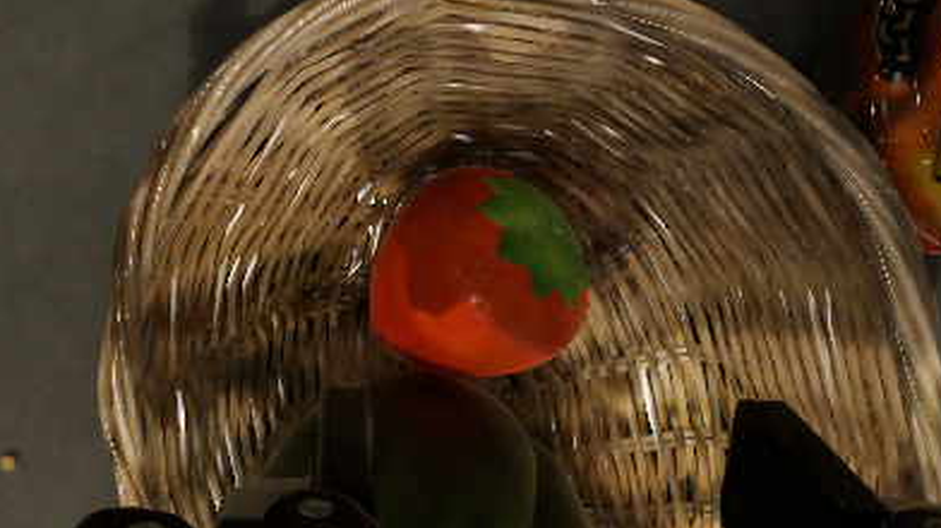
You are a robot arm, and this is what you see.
Operator: What's the depth to the red toy food?
Robot: 206 mm
Operator: The red toy food: how wide?
Robot: 45 mm
